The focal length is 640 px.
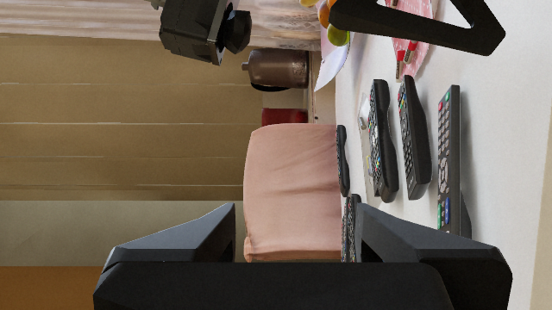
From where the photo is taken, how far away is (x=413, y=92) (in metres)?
0.744

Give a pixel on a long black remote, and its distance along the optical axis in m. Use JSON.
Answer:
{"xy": [450, 220], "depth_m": 0.558}

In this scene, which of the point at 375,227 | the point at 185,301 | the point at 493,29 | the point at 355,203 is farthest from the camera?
the point at 355,203

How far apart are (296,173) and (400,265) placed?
1.585 metres

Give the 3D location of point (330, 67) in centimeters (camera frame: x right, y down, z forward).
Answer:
(11.9, -19.0, 138.8)

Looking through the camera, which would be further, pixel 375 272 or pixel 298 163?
pixel 298 163

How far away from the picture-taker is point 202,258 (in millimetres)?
143

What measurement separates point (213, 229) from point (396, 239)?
4.5 cm

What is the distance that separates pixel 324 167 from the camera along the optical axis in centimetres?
172.4

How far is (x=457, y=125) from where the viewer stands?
0.581 m

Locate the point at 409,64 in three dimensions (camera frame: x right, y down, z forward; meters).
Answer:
(0.167, -0.114, 0.803)

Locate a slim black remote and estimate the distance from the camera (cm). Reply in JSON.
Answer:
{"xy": [345, 170], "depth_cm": 145.8}

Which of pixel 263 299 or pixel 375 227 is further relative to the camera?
pixel 375 227

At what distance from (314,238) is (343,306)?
4.978 feet

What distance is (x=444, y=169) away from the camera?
1.944 feet

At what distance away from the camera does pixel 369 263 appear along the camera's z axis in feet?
0.431

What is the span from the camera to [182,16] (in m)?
0.248

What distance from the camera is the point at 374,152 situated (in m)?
0.945

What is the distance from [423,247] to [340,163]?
133.5 centimetres
